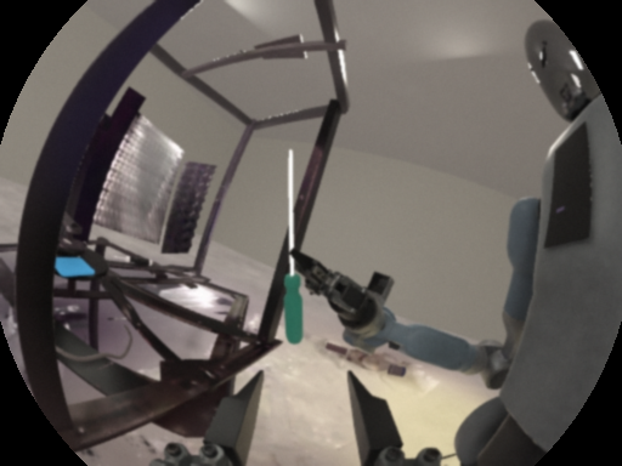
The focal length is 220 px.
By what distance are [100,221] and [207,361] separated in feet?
1.13

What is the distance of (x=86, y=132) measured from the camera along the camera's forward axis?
2.38 inches

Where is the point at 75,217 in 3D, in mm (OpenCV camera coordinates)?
(-420, -27, 237)

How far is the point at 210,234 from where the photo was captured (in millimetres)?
557

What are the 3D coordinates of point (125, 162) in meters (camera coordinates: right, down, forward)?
(-0.375, -0.144, 0.324)

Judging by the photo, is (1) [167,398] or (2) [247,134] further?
(2) [247,134]

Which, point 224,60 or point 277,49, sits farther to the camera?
point 224,60

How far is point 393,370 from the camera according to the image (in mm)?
1365

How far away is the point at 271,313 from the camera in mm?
343

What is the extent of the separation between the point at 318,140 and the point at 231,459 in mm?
423

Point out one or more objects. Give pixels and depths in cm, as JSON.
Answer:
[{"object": "green handled screwdriver", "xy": [293, 318], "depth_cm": 25.0}, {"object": "blue rectangular block", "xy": [68, 267], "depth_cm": 15.5}]

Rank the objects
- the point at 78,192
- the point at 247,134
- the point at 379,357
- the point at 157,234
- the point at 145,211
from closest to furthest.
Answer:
the point at 78,192
the point at 145,211
the point at 157,234
the point at 247,134
the point at 379,357

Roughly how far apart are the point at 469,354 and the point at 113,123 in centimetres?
83.1

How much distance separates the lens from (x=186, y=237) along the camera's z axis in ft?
1.68

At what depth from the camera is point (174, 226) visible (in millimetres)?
492

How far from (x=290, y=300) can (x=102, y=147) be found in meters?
0.42

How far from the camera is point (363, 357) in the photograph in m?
1.44

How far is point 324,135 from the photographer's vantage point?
0.38 meters
